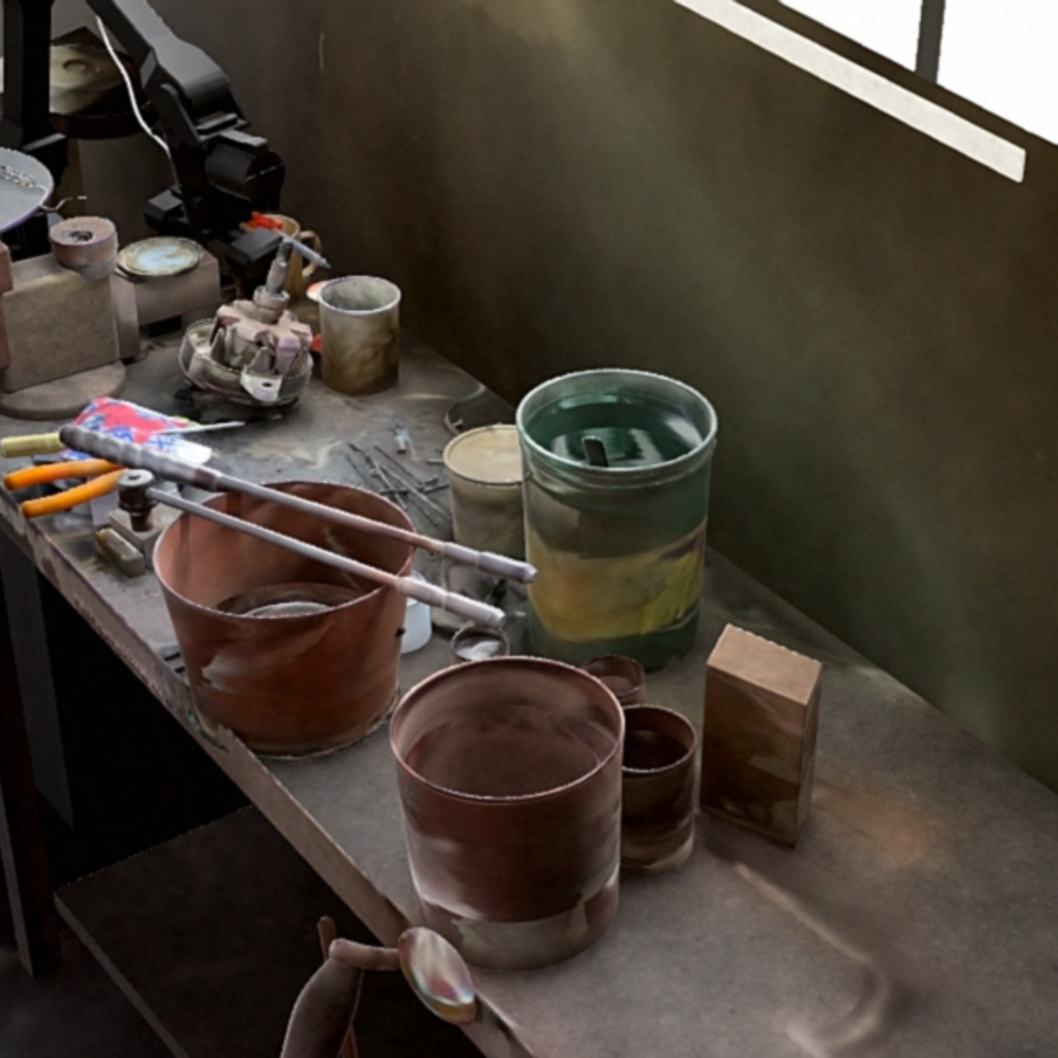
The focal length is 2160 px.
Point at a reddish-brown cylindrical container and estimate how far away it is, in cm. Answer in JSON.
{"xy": [516, 809], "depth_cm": 153.0}
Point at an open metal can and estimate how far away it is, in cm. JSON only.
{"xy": [366, 334], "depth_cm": 228.8}
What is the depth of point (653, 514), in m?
1.852
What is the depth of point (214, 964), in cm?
244.6
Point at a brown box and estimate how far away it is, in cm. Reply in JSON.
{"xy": [774, 691], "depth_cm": 169.4}
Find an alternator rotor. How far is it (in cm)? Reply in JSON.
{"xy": [248, 343], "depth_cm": 220.0}
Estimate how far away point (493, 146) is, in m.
2.343
